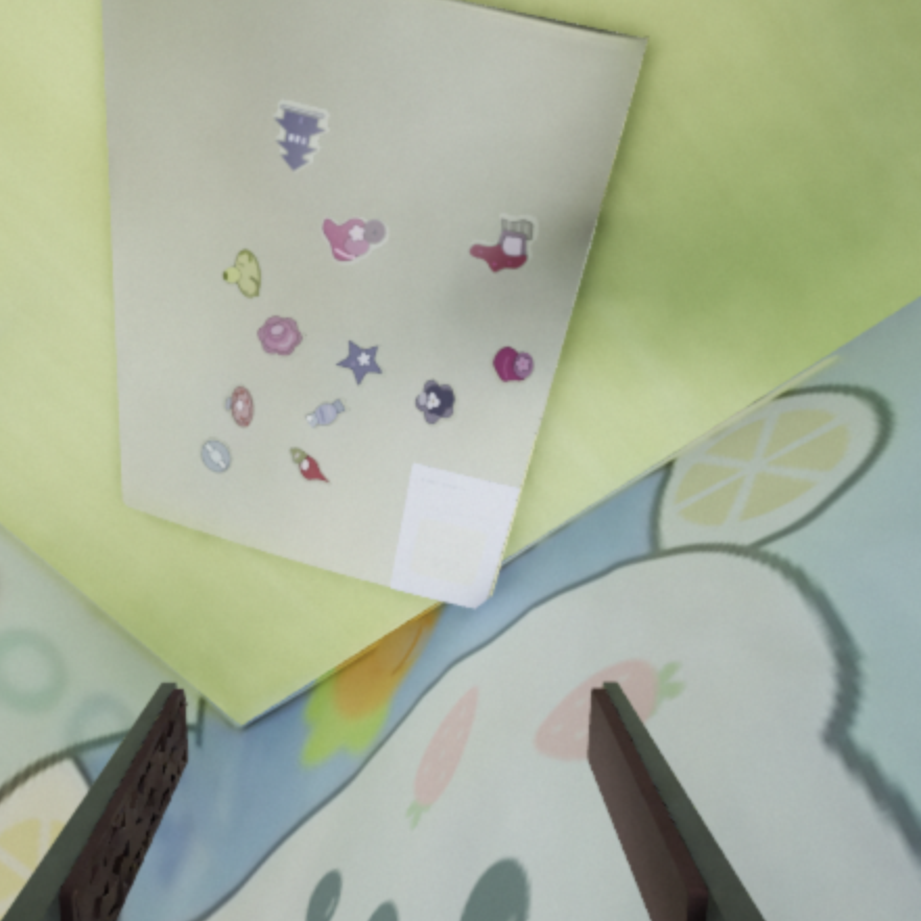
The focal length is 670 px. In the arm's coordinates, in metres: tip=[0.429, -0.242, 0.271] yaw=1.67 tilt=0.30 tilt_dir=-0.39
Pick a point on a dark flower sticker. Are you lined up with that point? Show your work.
Dark flower sticker: pixel (441, 408)
Spot straight below the gripper: (456, 372)
Error right in the picture ≈ -0.007 m
Error up in the picture ≈ -0.020 m
Picture right, in the arm's axes = (cos(yaw), sin(yaw)) = (cos(1.67), sin(1.67)) = (-0.099, 0.995)
Picture up, in the arm's axes = (-sin(yaw), cos(yaw)) = (-0.995, -0.099)
Move = error right * picture right + error up * picture up = -0.007 * (-0.099, 0.995) + (-0.020) * (-0.995, -0.099) = (0.021, -0.005) m
Target = tip + move = (0.429, -0.242) + (0.021, -0.005) = (0.450, -0.247) m
Distance to move = sqrt(0.021^2 + (-0.005)^2) = 0.022 m
Lined up (within 0.02 m)? 0.022 >= 0.02, so no
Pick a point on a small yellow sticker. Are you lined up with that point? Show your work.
Small yellow sticker: pixel (245, 260)
Spot straight below the gripper: (456, 372)
Error right in the picture ≈ -0.114 m
Error up in the picture ≈ 0.055 m
Picture right, in the arm's axes = (cos(yaw), sin(yaw)) = (cos(1.67), sin(1.67)) = (-0.099, 0.995)
Picture up, in the arm's axes = (-sin(yaw), cos(yaw)) = (-0.995, -0.099)
Move = error right * picture right + error up * picture up = -0.114 * (-0.099, 0.995) + 0.055 * (-0.995, -0.099) = (-0.043, -0.119) m
Target = tip + move = (0.429, -0.242) + (-0.043, -0.119) = (0.386, -0.361) m
Distance to move = sqrt((-0.043)^2 + (-0.119)^2) = 0.127 m
Lined up (within 0.02 m)? 0.127 >= 0.02, so no
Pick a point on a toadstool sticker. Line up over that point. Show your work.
Toadstool sticker: pixel (527, 232)
Spot straight below the gripper: (456, 372)
Error right in the picture ≈ 0.031 m
Error up in the picture ≈ 0.074 m
Picture right, in the arm's axes = (cos(yaw), sin(yaw)) = (cos(1.67), sin(1.67)) = (-0.099, 0.995)
Picture up, in the arm's axes = (-sin(yaw), cos(yaw)) = (-0.995, -0.099)
Move = error right * picture right + error up * picture up = 0.031 * (-0.099, 0.995) + 0.074 * (-0.995, -0.099) = (-0.077, 0.024) m
Target = tip + move = (0.429, -0.242) + (-0.077, 0.024) = (0.352, -0.218) m
Distance to move = sqrt((-0.077)^2 + 0.024^2) = 0.081 m
Lined up before the move (within 0.02 m)? 0.081 >= 0.02, so no
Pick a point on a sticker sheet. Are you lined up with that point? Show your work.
Sticker sheet: pixel (556, 111)
Spot straight below the gripper: (456, 372)
Error right in the picture ≈ 0.039 m
Error up in the picture ≈ 0.127 m
Picture right, in the arm's axes = (cos(yaw), sin(yaw)) = (cos(1.67), sin(1.67)) = (-0.099, 0.995)
Picture up, in the arm's axes = (-sin(yaw), cos(yaw)) = (-0.995, -0.099)
Move = error right * picture right + error up * picture up = 0.039 * (-0.099, 0.995) + 0.127 * (-0.995, -0.099) = (-0.130, 0.026) m
Target = tip + move = (0.429, -0.242) + (-0.130, 0.026) = (0.299, -0.216) m
Distance to move = sqrt((-0.130)^2 + 0.026^2) = 0.133 m
Lined up (within 0.02 m)? 0.133 >= 0.02, so no
